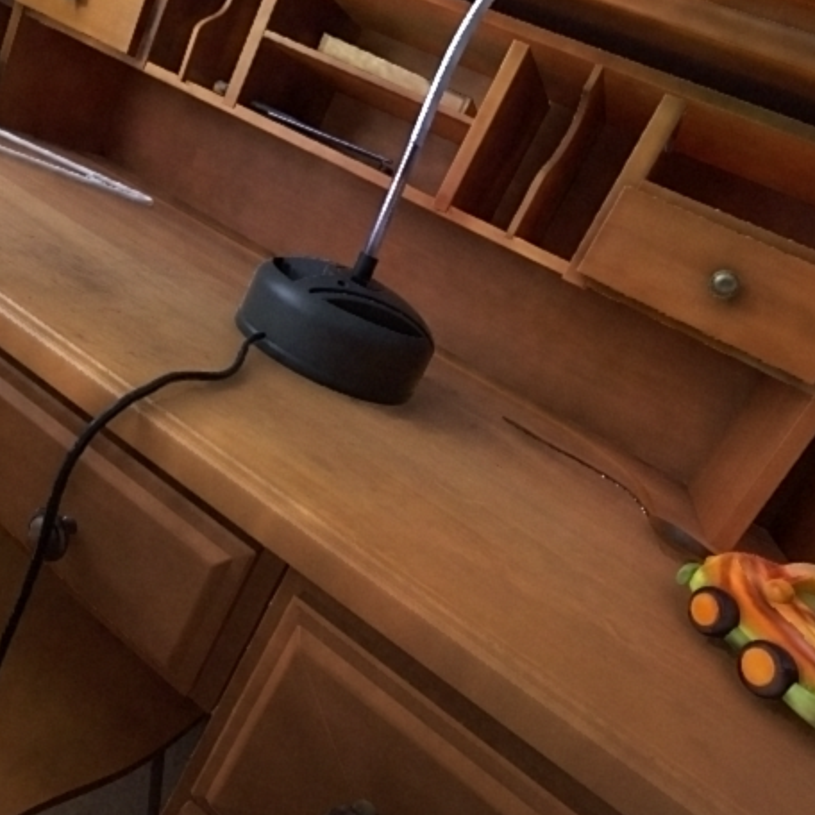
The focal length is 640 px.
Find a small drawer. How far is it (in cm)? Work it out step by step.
Location: (778, 301)
Endpoints: (704, 332), (749, 237)
Apparent size = √((749 − 704)² + (332 − 237)²) = 105 px
Real size ≈ 8.2 cm
Distance = focal length × real size / apparent size = 640 × 8.2 / 105 = 50.0 cm
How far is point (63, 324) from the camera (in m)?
0.374
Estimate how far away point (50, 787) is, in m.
0.430
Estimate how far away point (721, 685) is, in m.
0.328
